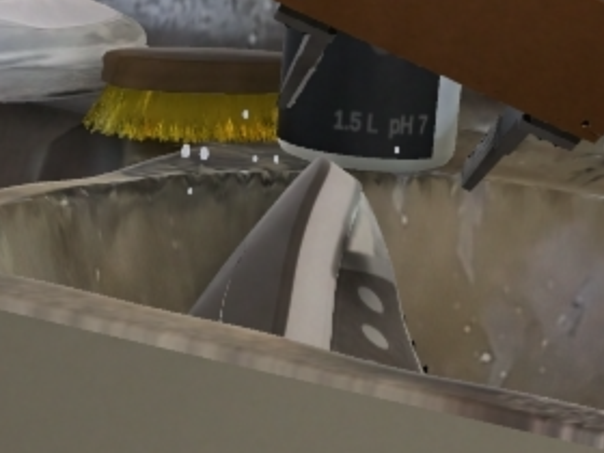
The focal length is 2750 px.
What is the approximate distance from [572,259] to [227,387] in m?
0.470

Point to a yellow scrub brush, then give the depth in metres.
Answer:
(184, 102), 1.432 metres

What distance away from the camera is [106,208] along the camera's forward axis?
4.278 ft

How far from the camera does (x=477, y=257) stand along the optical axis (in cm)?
138.7

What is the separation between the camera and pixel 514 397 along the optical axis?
895 millimetres

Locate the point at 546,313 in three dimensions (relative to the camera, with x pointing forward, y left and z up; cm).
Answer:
(137.0, -12.2, -4.4)

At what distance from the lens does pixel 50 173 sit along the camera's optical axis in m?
1.471

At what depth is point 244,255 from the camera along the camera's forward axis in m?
1.275

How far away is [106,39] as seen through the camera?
146.5 centimetres

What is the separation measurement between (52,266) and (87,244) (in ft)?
0.100

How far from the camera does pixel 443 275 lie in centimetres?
138.5

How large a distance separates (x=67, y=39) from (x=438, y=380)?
59.2 cm

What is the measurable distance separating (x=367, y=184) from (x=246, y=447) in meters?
0.469

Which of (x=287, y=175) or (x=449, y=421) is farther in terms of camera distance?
(x=287, y=175)

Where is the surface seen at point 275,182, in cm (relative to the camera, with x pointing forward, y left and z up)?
(137.5, 1.3, 2.2)

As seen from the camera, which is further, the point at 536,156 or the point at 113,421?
the point at 536,156

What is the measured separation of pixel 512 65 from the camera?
45.67 inches

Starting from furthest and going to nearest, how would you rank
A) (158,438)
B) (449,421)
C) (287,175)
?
1. (287,175)
2. (158,438)
3. (449,421)
